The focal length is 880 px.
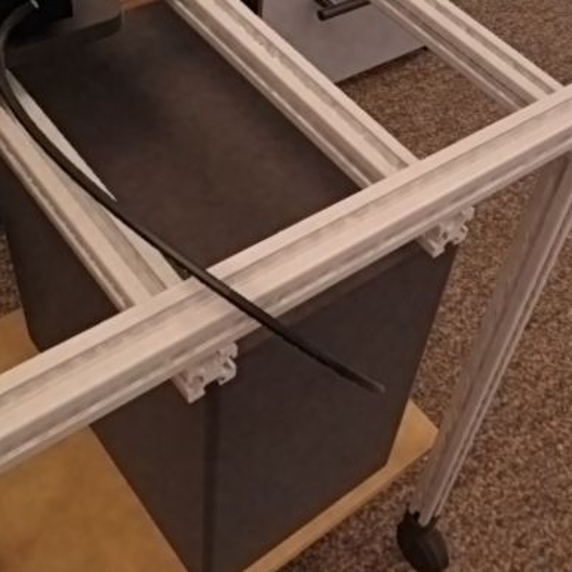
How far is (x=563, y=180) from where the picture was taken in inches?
16.66

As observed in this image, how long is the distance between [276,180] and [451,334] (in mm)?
541

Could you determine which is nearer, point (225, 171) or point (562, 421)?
point (225, 171)

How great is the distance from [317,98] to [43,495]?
1.225ft

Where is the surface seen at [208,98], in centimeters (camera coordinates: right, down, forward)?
(-4.4, -10.6, 49.3)

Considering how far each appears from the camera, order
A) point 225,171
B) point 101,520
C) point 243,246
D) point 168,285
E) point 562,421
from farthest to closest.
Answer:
point 562,421 → point 101,520 → point 225,171 → point 243,246 → point 168,285

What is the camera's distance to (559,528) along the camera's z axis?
0.825m

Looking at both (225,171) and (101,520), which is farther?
(101,520)

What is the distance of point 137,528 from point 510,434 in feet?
1.360

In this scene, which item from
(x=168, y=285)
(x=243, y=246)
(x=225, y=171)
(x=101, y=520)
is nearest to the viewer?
(x=168, y=285)

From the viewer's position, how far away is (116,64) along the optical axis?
50.5 cm

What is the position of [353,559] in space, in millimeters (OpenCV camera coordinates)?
(61, 239, 798)

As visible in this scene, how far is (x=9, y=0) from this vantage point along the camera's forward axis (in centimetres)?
34.3

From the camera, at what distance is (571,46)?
4.288ft

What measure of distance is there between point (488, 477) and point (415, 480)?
7.2 centimetres

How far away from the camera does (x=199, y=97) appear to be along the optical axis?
0.493 meters

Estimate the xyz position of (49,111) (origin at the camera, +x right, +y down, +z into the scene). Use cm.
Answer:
(-12.5, -9.4, 47.6)

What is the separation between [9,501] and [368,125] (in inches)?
15.46

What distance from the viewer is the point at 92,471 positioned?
2.126 feet

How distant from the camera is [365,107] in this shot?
46.35 inches

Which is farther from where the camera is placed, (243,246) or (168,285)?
(243,246)

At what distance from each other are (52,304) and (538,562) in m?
0.499

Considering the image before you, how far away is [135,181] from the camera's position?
0.449m
